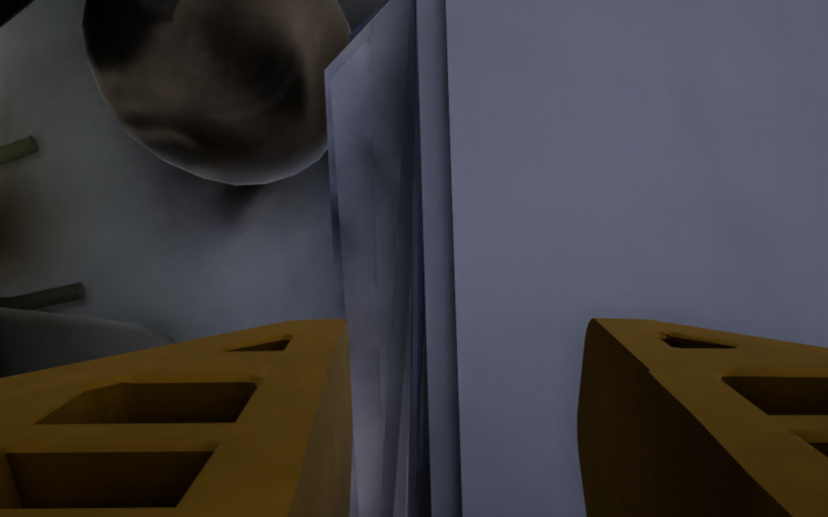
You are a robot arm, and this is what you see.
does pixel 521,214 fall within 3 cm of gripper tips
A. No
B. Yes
A

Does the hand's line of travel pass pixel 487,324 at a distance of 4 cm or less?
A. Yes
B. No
A

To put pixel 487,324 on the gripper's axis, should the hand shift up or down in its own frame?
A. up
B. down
B

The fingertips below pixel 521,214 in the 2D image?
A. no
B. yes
B

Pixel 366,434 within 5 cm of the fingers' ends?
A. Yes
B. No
B

